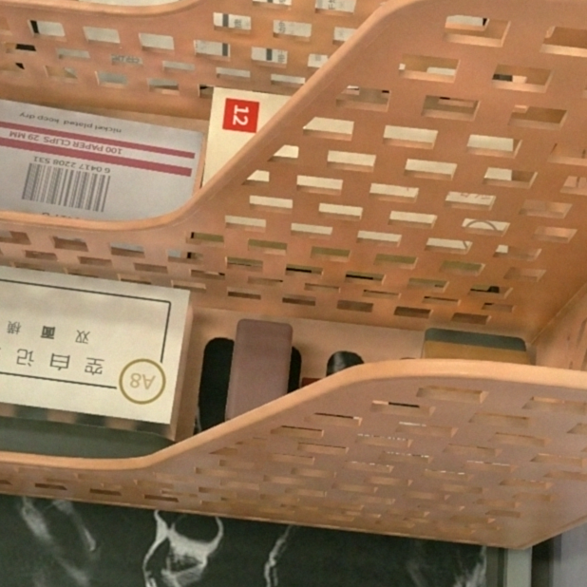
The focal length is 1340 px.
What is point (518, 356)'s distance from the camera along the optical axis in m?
0.502

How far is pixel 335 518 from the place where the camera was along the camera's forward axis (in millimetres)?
487

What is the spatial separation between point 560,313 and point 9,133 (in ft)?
0.725

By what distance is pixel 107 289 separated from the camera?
0.489 metres

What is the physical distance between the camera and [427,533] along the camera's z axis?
1.633 ft

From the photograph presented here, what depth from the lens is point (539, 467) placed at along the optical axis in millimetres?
338

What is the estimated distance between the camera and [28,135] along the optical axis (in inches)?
20.37

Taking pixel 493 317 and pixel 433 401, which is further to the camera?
pixel 493 317

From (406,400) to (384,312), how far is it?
233mm

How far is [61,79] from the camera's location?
20.78 inches

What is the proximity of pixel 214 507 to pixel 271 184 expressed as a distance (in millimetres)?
151

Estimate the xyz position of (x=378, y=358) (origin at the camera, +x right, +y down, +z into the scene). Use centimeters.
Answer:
(3.3, 2.6, 52.5)

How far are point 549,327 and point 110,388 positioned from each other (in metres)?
0.164

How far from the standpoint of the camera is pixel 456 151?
0.352m

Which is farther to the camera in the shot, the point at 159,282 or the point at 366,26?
the point at 159,282

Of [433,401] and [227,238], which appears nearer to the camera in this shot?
[433,401]

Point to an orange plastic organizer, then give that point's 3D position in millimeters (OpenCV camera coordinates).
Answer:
(557,378), at (48, 16, 245)

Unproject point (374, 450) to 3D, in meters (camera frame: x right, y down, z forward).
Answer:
(0.021, 0.040, 0.338)
